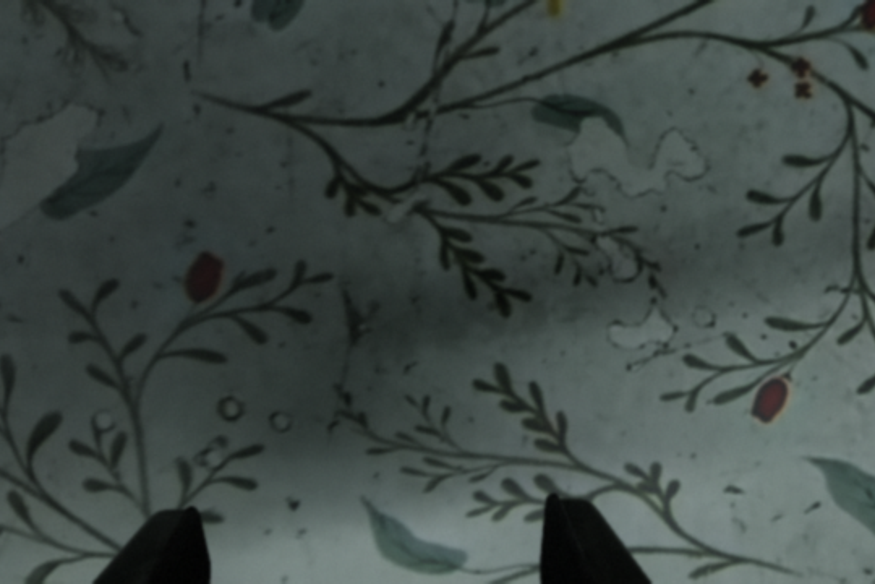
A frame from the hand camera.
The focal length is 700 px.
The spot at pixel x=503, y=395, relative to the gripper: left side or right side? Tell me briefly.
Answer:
Right, no doubt.
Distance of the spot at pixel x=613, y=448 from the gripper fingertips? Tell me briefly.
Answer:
My estimate: 8 cm.
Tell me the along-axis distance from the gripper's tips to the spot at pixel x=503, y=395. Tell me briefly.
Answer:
Roughly 6 cm.
